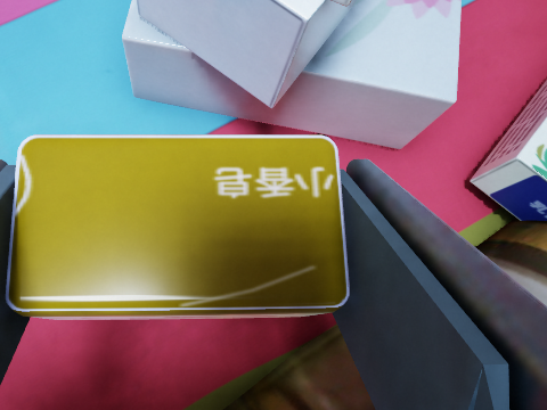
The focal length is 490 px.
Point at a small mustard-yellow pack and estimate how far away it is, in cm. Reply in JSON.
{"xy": [226, 203], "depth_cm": 6.7}
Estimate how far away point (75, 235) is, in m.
0.065
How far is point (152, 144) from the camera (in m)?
0.069
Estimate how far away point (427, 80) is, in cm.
12.0
